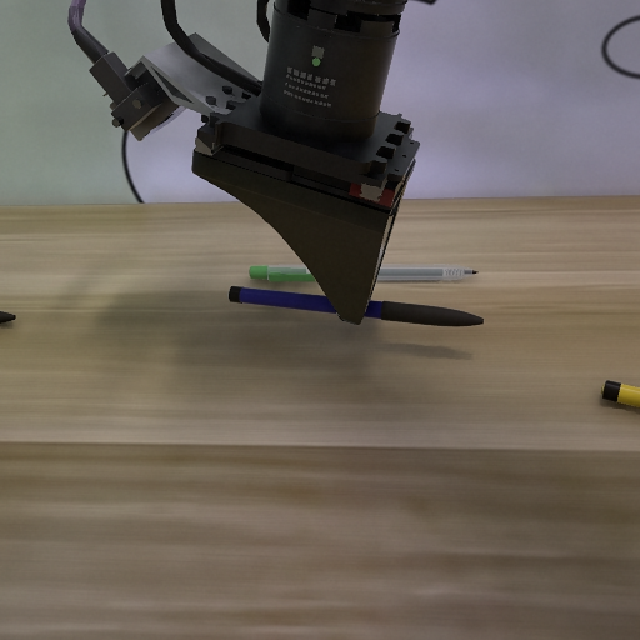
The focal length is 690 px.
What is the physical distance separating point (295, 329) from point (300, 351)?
2.5 centimetres

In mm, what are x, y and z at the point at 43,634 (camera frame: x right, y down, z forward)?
(-97, 111, 243)

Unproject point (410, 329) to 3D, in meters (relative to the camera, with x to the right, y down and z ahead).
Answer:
(0.053, 0.006, 0.408)

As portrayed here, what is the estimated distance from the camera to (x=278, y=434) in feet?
1.086

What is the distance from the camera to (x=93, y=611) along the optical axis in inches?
9.86

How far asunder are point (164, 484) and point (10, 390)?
0.123 metres

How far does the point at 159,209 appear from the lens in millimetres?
591

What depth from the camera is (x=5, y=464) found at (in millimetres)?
321

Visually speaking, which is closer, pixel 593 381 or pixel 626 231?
pixel 593 381

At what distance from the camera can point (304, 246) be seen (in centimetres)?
35.3

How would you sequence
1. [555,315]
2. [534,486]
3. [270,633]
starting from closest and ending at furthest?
1. [270,633]
2. [534,486]
3. [555,315]

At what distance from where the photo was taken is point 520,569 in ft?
0.849

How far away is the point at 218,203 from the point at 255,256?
4.66 inches

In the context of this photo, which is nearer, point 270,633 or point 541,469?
point 270,633

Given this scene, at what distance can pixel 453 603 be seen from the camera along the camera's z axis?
0.247 m

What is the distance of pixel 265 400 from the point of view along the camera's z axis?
1.162 feet

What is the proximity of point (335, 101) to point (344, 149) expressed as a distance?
0.021 m
